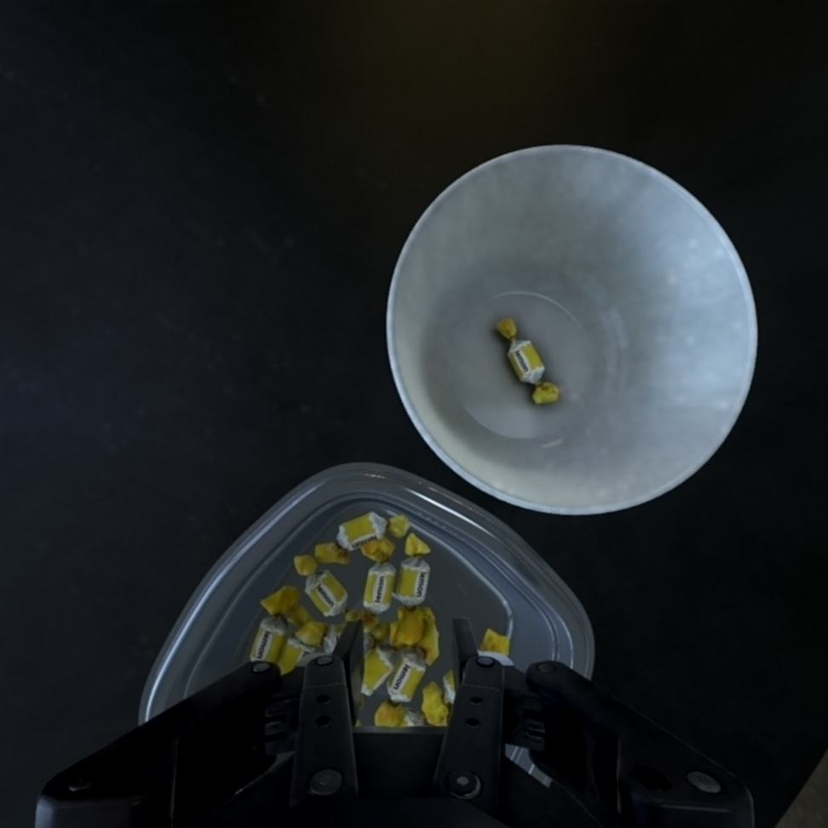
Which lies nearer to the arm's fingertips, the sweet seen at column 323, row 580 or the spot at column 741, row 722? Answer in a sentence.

Of the sweet seen at column 323, row 580 and the spot at column 741, row 722, the one with less distance to the fingertips is the sweet seen at column 323, row 580.

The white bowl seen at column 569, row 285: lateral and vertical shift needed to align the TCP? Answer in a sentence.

The planar move that aligns the end effector with the white bowl seen at column 569, row 285 is 0.096 metres to the right and 0.185 metres up.

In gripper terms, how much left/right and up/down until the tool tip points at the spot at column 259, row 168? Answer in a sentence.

For a straight-on approach to the spot at column 259, row 168, shift the end effector 0.094 metres to the left and 0.262 metres up.

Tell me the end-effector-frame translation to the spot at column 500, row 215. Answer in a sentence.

The TCP reaches the spot at column 500, row 215 after a tool-frame translation of 0.046 metres to the right, 0.203 metres up and 0.007 metres forward.

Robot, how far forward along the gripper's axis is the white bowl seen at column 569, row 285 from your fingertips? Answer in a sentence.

Along the gripper's pointing direction, the white bowl seen at column 569, row 285 lies ahead of the fingertips by 0.047 metres.

